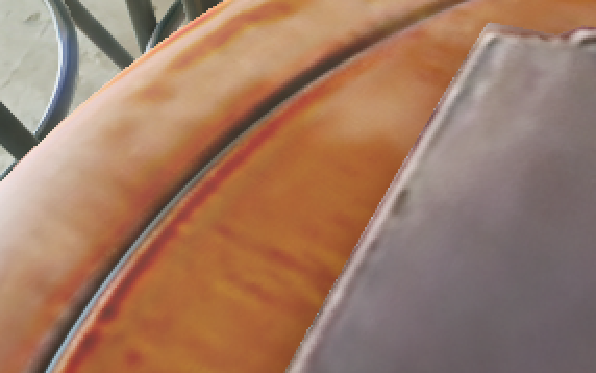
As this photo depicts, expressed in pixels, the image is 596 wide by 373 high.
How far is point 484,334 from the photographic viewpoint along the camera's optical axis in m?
0.117

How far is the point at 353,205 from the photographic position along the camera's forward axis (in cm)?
14.2

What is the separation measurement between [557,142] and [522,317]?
0.034 meters

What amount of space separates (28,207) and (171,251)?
0.099 feet

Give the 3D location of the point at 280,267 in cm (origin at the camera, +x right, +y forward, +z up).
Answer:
(-0.3, 13.8, -1.4)

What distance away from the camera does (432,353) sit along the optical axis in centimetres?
11.8

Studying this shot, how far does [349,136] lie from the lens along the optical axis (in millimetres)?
150

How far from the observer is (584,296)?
117 millimetres

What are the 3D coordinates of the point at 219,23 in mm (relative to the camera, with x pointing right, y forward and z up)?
(-16, 176, 34)

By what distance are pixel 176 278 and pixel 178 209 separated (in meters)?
0.014

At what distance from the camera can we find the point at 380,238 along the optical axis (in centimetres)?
13.4

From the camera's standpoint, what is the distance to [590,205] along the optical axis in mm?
125

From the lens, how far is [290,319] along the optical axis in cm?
13.2

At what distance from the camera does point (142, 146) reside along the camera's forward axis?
157mm

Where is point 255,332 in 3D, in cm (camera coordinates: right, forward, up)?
(-0.7, 13.2, -2.4)
